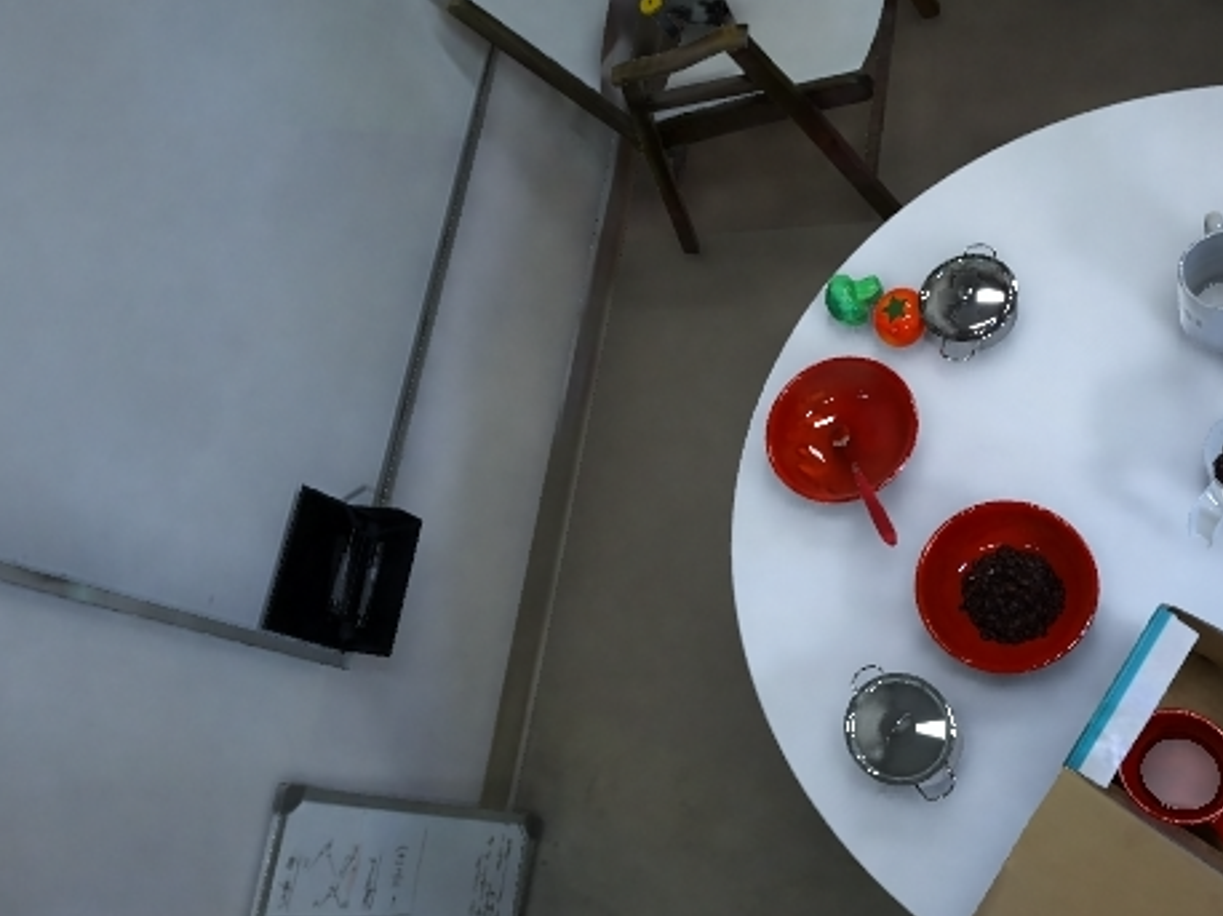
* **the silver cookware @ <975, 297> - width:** 9.8 cm
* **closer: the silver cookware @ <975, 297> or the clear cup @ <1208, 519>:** the clear cup
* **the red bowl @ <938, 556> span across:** 16.0 cm
